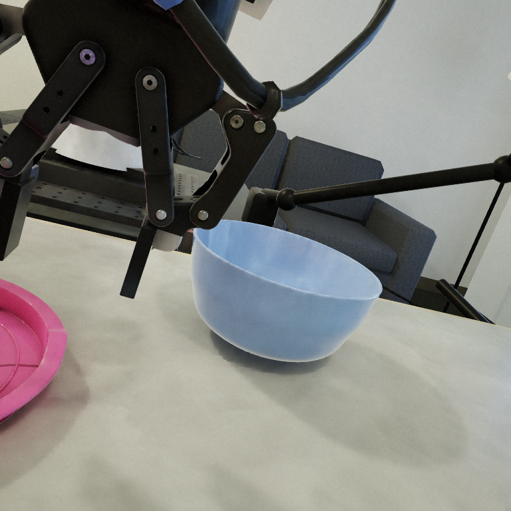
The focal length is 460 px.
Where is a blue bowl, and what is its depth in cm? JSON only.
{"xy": [282, 294], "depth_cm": 28.8}
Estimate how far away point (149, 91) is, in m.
0.189
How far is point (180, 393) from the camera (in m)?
0.278
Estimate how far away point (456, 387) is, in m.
0.396
